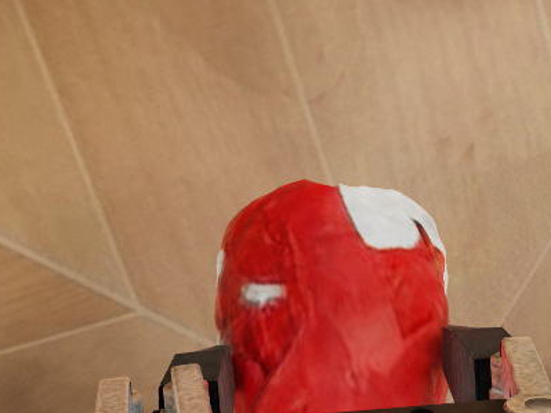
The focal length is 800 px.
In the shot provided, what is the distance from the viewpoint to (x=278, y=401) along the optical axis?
202 mm

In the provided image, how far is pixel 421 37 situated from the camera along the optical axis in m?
0.446

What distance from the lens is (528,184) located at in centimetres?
46.1

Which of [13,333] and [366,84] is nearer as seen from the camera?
[366,84]

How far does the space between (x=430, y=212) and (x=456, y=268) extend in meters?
0.039

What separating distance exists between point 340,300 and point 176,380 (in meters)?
0.061

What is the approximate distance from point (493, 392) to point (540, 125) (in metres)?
0.318

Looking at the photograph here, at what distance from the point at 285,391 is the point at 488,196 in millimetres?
296

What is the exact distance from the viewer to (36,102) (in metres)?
0.478

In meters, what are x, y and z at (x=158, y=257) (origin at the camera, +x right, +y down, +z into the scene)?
(-0.073, 0.032, 0.495)

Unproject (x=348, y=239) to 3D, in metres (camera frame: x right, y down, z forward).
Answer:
(0.018, 0.008, 0.200)

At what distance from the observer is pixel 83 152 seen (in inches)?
19.01

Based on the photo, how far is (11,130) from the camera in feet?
1.588

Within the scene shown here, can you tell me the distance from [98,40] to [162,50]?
3.8cm

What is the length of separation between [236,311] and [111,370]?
0.336 meters

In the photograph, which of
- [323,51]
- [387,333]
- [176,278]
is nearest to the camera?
[387,333]

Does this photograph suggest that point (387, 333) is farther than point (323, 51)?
No

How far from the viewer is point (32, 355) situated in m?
0.521

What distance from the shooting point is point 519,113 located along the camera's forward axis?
45.1 centimetres

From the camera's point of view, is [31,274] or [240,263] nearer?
[240,263]

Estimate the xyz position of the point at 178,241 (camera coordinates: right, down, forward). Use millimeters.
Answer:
(-59, 21, 491)

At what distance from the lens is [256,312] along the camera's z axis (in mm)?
202

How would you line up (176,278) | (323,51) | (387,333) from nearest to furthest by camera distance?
(387,333), (323,51), (176,278)
